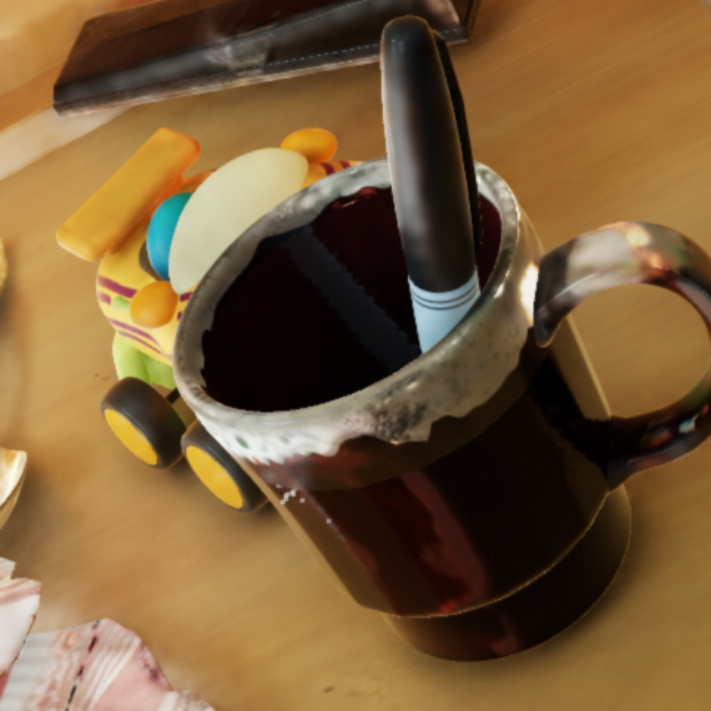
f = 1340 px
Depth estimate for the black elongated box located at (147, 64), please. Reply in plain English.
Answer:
Approximately 54.5 centimeters.
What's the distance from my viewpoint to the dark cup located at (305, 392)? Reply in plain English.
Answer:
Approximately 29.6 centimeters.
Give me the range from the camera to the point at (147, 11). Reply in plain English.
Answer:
56.8 centimeters.
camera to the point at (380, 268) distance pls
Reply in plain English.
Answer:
Roughly 29.4 centimeters from the viewpoint.
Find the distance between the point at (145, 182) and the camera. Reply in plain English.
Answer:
It's roughly 38.6 centimeters from the lens.
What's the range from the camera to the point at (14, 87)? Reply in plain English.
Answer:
61.6 centimeters from the camera.
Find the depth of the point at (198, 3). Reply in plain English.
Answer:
It's about 55.0 centimeters away.
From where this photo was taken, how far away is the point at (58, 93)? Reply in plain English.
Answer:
About 57.0 centimeters.
